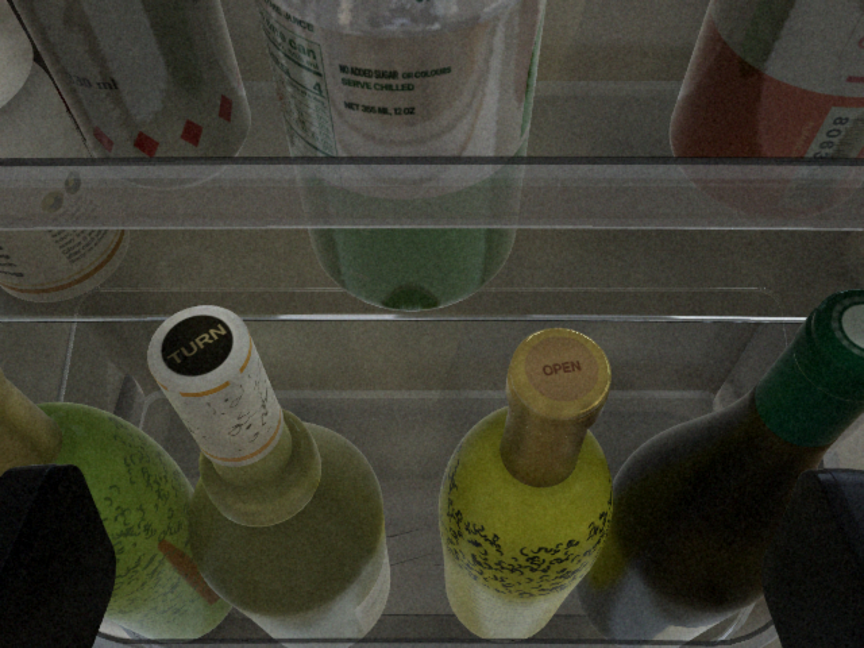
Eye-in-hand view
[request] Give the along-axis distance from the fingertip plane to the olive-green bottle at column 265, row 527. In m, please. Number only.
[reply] 0.110
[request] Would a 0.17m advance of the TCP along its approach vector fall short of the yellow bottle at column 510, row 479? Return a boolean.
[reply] false
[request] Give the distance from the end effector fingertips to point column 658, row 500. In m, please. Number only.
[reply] 0.224
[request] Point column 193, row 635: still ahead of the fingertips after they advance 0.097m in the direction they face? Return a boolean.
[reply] true
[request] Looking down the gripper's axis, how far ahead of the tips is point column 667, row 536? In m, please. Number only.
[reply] 0.114
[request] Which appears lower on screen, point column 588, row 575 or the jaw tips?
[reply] point column 588, row 575
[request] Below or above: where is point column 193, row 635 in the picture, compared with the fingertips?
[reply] below
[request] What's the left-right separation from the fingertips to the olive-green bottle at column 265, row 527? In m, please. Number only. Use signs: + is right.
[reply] -0.063
